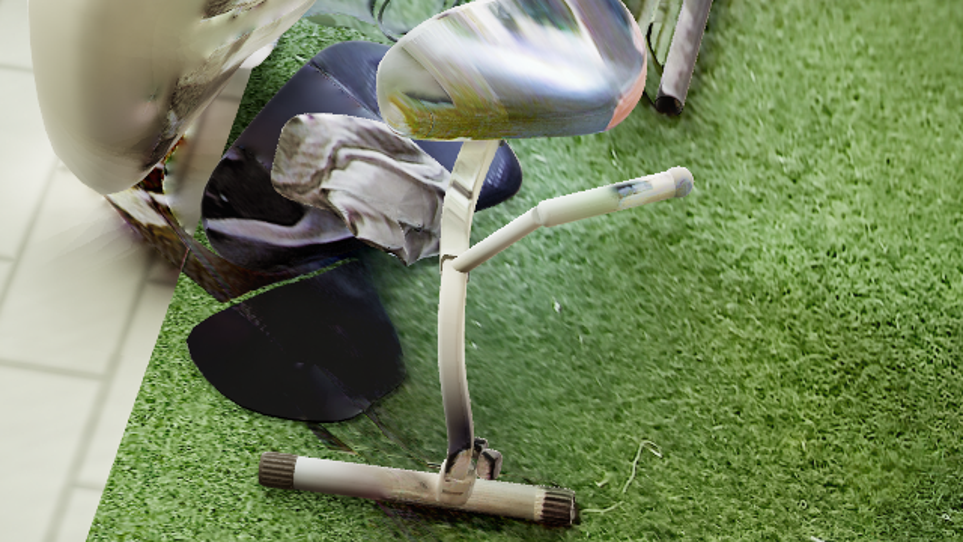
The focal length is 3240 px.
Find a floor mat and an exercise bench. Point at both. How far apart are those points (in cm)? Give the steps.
Floor mat: pixel (343, 330), depth ~ 481.5 cm
Exercise bench: pixel (449, 94), depth ~ 457.1 cm
Difference across the image ~ 37.4 cm
Depth difference = 481.5 - 457.1 = 24.4 cm
Straight-line distance = sqrt(difference across the image**2 + depth difference**2) = sqrt(37.4**2 + 24.4**2) = 44.7 cm
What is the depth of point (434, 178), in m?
4.929
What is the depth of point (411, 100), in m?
4.568
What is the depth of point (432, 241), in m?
4.911
